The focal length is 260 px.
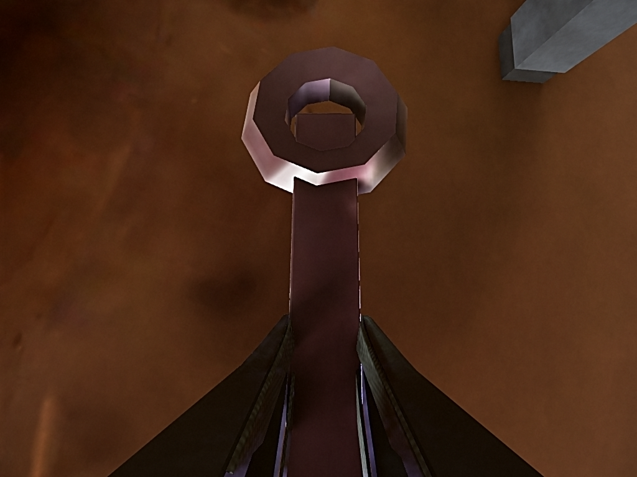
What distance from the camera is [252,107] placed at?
108mm

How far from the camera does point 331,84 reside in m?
0.115

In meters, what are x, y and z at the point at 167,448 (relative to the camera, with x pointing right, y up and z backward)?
(-0.023, -0.032, -0.040)

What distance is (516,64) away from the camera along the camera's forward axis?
0.195m

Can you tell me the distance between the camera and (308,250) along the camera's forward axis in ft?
0.314

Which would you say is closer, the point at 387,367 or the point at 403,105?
the point at 387,367

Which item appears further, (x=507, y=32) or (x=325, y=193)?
(x=507, y=32)

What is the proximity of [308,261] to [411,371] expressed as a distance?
4.8 cm

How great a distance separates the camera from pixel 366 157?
9.9 centimetres

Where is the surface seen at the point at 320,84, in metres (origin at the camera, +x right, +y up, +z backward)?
(0.001, 0.067, -0.114)

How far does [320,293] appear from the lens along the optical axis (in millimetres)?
92

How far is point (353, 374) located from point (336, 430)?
0.017 m

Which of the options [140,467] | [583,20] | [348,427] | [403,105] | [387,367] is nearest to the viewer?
[140,467]

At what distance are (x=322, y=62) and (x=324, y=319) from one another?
0.105 m

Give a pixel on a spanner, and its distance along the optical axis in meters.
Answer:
[321, 249], 0.096 meters

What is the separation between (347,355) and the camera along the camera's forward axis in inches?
3.47

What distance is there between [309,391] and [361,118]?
4.39 inches

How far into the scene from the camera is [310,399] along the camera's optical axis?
3.36 inches
